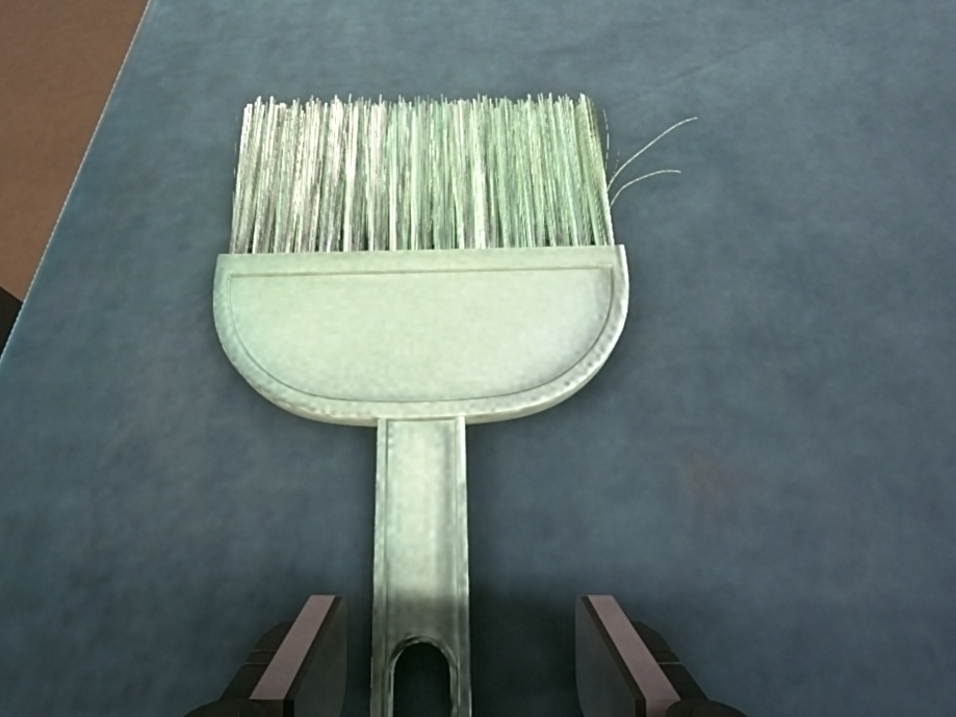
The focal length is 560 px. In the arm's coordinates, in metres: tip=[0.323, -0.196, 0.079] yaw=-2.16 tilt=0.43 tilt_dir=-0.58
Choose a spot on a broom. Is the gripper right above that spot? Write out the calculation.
Broom: pixel (501, 353)
Spot straight below the gripper: (461, 650)
Offset right in the image ≈ 0.011 m
Offset up in the image ≈ 0.069 m
Image right, in the arm's axes = (cos(yaw), sin(yaw)) = (cos(-2.16), sin(-2.16)) = (-0.556, -0.831)
Image up, in the arm's axes = (-sin(yaw), cos(yaw)) = (0.831, -0.556)
Move = offset right × image right + offset up × image up = 0.011 × (-0.556, -0.831) + 0.069 × (0.831, -0.556) = (0.051, -0.048) m
Goal = tip + move = (0.323, -0.196) + (0.051, -0.048) = (0.374, -0.244) m
Length of the move = √(0.051² + (-0.048)²) = 0.070 m
Lined up (within 0.02 m)? 0.070 ≥ 0.02, so no
